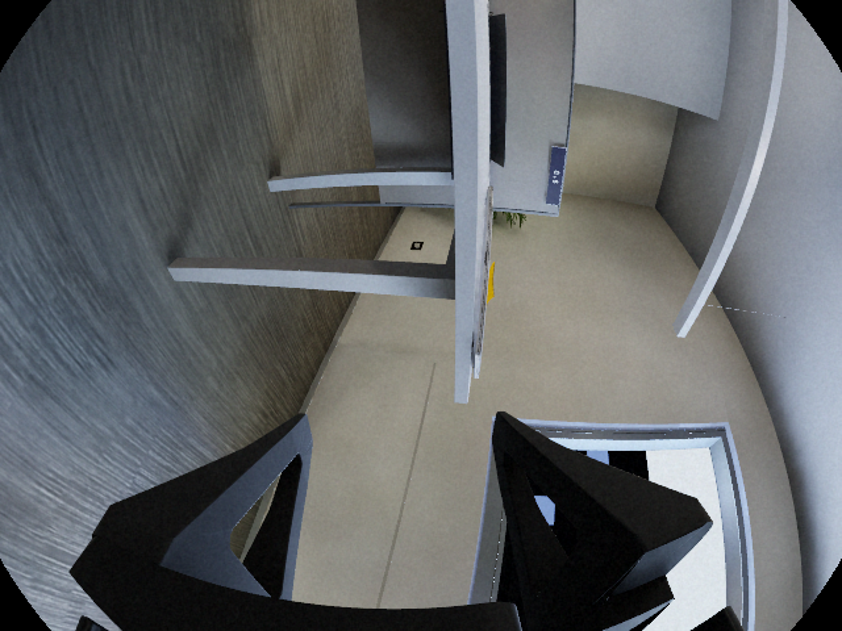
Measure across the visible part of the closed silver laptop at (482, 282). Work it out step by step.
Physical size ≈ 34.9 cm
Endpoints: (474, 377), (492, 186)
Size in pixels = √((492 − 474)² + (377 − 186)²) = 192 px
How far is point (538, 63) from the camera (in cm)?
78.7
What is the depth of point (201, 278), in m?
0.760
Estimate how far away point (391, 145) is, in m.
1.091
